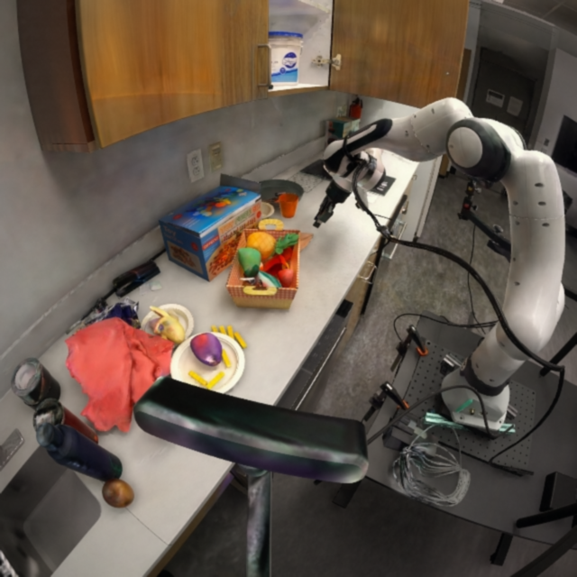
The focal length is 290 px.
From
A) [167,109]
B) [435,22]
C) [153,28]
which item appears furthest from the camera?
[435,22]

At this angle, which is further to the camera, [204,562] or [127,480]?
[204,562]

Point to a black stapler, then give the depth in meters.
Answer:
(138,277), 0.831 meters

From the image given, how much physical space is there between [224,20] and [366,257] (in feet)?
2.676

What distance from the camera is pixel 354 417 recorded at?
55.46 inches

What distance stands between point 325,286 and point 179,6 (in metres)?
0.786

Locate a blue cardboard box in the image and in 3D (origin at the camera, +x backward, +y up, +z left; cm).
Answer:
[218, 222], at (-78.6, 18.7, 19.7)

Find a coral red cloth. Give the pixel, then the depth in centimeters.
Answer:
(98, 365), 53.4 centimeters

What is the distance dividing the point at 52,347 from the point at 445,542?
181.8 cm

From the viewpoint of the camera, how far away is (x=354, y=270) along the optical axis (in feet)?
2.983

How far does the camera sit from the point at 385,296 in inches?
81.37

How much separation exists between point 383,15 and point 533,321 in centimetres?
95.6

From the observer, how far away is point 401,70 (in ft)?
2.260

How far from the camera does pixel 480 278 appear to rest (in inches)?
13.55

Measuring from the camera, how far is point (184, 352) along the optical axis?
0.665 m

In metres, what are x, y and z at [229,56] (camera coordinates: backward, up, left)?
(-0.446, 0.471, 0.120)

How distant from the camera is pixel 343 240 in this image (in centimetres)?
103.1

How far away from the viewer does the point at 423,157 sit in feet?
1.744

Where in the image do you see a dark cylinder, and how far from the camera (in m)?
(20, 378), 0.482 m

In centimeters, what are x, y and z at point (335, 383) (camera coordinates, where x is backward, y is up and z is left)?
(-156.2, -53.8, -26.8)

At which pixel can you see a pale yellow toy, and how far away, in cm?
[167, 329], 65.3 cm

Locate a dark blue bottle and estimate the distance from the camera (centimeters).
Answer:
(87, 461), 34.6 centimeters

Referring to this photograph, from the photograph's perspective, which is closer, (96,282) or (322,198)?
(96,282)
